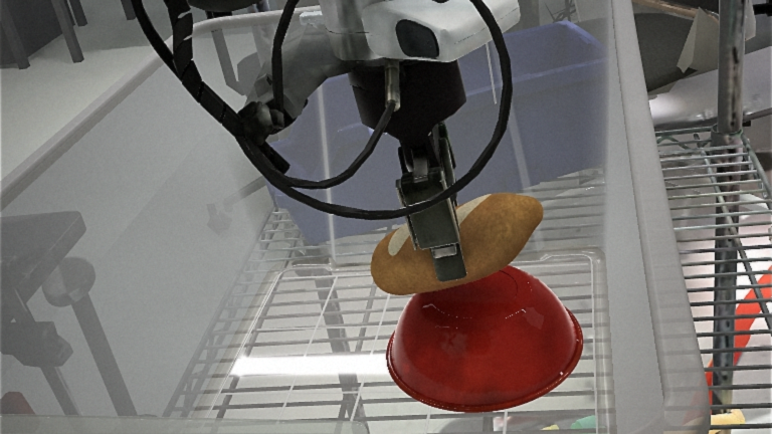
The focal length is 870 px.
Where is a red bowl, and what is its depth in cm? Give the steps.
Pixel: (469, 338)
Edges: (389, 373), (574, 317)
Size in pixels = √((574 − 389)² + (373 − 317)²) = 193 px
True size ≈ 15.4 cm
Distance = focal length × true size ÷ size in pixels = 870 × 15.4 ÷ 193 = 69.4 cm
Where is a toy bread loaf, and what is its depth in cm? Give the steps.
Pixel: (493, 227)
Edges: (372, 277), (543, 214)
Size in pixels = √((543 − 372)² + (277 − 214)²) = 182 px
True size ≈ 13.7 cm
Distance = focal length × true size ÷ size in pixels = 870 × 13.7 ÷ 182 = 65.5 cm
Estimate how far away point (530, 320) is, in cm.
64.9
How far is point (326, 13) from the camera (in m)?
0.548
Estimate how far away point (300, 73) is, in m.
0.549
